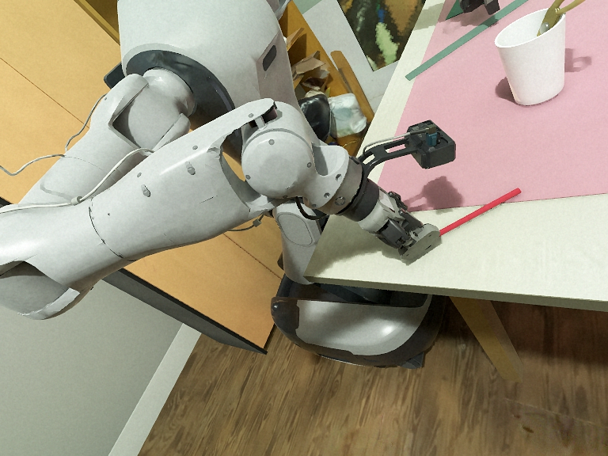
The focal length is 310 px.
Query: depth from camera for the red pencil at (462, 222)
Answer in inches.
Result: 17.2 inches
Query: depth from camera for the long green ruler at (498, 15)
Answer in inches.
Result: 28.6 inches
Query: depth from camera for the white cup at (541, 79)
Answer in inches.
Result: 18.1 inches
